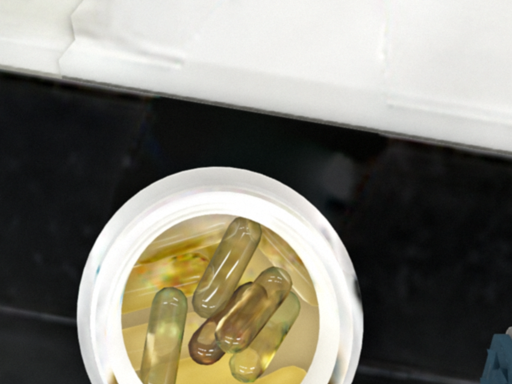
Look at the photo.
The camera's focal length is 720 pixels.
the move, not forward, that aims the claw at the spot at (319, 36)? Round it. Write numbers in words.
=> Three centimetres right / two centimetres up.
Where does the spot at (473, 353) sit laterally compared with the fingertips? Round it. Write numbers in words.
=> Six centimetres right.
